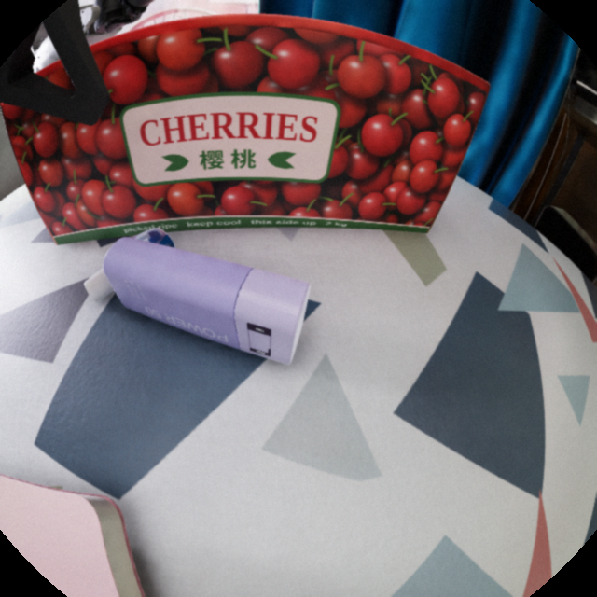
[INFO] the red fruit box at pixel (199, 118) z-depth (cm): 10
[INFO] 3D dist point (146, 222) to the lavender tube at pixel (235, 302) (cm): 11
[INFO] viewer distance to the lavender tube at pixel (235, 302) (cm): 8
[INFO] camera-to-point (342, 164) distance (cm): 13
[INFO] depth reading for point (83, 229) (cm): 13
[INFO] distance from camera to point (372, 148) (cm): 12
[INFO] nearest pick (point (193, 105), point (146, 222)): point (193, 105)
